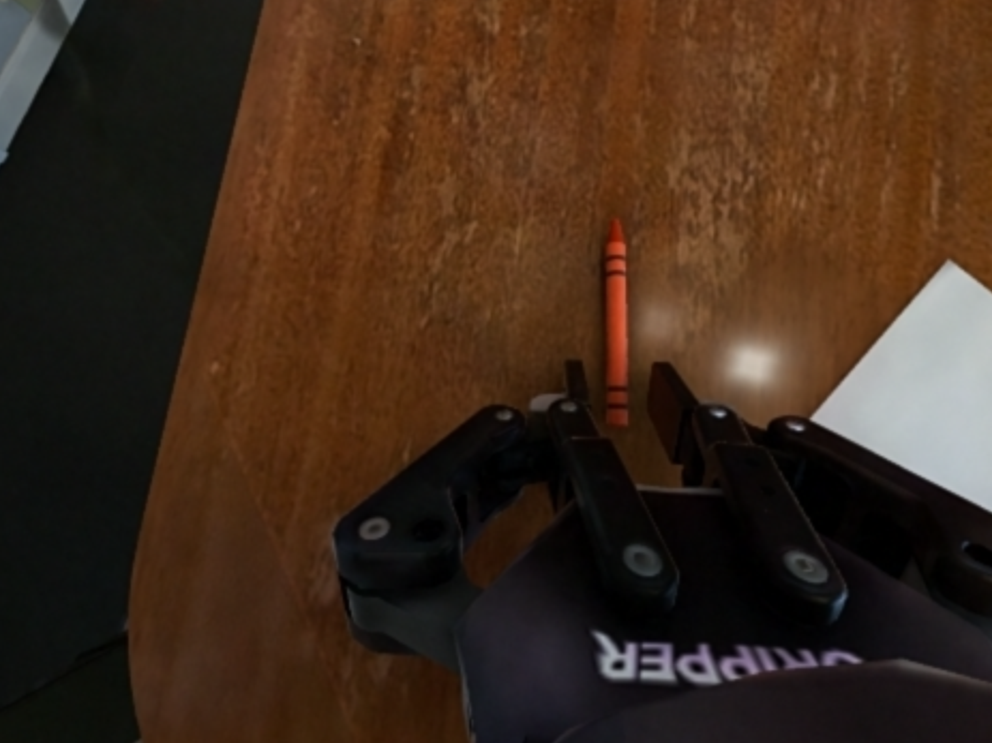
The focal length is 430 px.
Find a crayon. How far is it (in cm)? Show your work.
Pixel: (615, 273)
Opposite edges: (617, 218), (617, 426)
Apparent size = 426 − 218 = 208 px
Physical size ≈ 8.6 cm
Depth = focal length × physical size / apparent size = 430 × 8.6 / 208 = 17.8 cm
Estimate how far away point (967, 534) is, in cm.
8.0
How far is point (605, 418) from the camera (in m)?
0.176
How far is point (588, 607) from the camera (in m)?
0.067
